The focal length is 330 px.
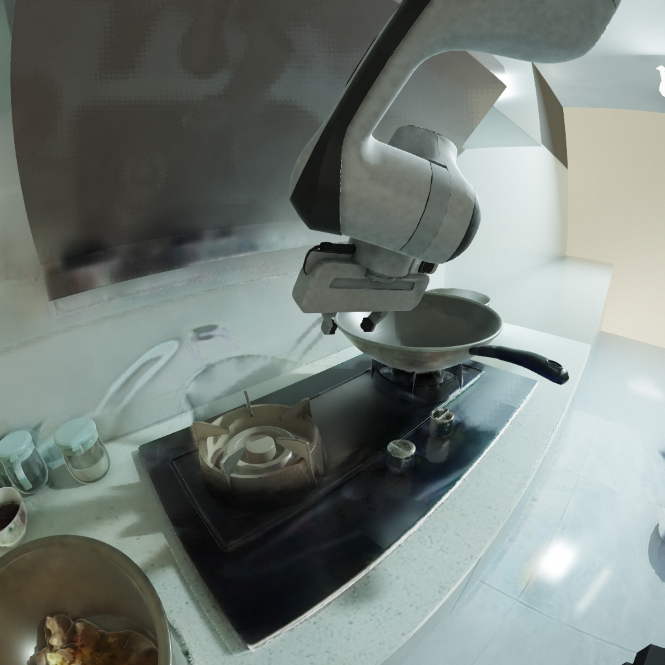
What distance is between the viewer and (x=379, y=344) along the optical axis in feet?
1.769

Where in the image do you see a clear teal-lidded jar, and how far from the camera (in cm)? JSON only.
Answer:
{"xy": [26, 475], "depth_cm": 36.2}

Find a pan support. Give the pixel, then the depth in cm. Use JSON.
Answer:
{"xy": [217, 436], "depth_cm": 50.9}

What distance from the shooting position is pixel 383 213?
0.257 meters

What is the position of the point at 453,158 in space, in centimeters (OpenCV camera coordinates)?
(12.8, -18.4, 30.0)

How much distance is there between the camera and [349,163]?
0.235 meters

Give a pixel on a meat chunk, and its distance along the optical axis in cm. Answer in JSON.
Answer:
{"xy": [138, 643], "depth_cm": 18.4}

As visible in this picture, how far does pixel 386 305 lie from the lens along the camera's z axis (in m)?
0.467

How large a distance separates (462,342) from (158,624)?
2.357 feet

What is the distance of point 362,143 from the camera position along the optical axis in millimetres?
228

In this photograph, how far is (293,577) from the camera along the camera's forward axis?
303 mm

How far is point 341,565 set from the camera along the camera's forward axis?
0.318 m

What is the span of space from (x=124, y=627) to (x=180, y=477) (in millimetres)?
258

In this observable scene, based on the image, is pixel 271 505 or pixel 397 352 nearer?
pixel 271 505

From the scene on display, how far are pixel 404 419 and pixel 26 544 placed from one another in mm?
613

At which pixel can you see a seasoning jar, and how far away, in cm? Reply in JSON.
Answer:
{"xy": [78, 432], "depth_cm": 42.1}

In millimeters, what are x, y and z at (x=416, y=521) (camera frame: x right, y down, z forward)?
(109, 244, 371)

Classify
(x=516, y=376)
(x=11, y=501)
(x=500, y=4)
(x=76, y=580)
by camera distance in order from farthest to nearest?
1. (x=516, y=376)
2. (x=11, y=501)
3. (x=76, y=580)
4. (x=500, y=4)

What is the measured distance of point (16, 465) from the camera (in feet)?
1.100

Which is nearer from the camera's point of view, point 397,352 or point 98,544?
point 98,544

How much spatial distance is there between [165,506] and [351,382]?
1.529 feet
